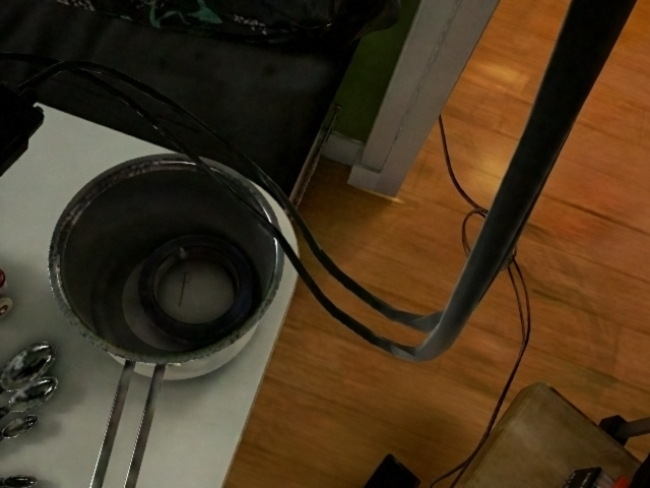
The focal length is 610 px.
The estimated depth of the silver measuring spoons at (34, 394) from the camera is 49.4 centimeters.
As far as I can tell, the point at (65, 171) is 58.4 centimeters from the camera.
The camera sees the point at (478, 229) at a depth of 145.5 centimeters.
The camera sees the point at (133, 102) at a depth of 36.3 centimeters.
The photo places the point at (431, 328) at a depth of 15.4 centimeters.
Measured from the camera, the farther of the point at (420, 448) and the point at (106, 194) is the point at (420, 448).
